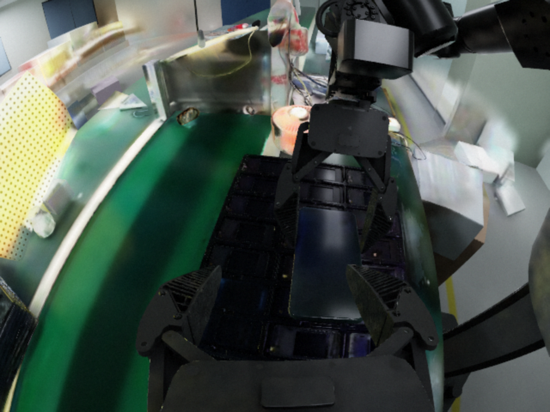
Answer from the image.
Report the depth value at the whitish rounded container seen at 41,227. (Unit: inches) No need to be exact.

19 in

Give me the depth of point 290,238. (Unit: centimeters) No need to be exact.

29 cm

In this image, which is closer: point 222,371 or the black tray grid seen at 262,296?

point 222,371

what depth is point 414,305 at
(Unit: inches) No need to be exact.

5 in

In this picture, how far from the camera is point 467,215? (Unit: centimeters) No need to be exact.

67 cm

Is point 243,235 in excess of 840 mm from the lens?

no

